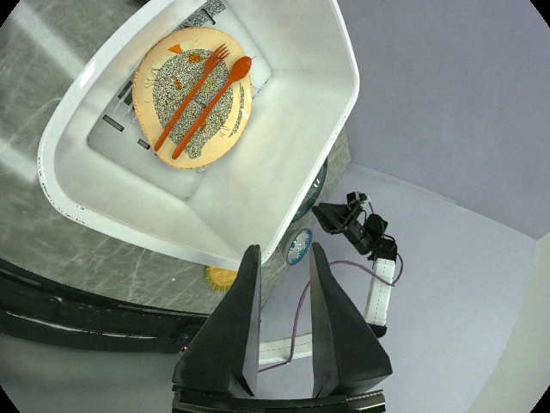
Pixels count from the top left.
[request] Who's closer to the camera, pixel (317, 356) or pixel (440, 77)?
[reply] Pixel (317, 356).
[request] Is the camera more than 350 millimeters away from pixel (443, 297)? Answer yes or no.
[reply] Yes.
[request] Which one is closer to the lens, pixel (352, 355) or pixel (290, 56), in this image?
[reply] Pixel (352, 355).
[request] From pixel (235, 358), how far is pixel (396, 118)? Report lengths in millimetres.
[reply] 680 millimeters.
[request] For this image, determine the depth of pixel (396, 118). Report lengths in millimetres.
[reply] 553 millimeters.
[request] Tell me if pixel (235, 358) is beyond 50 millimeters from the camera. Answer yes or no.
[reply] Yes.
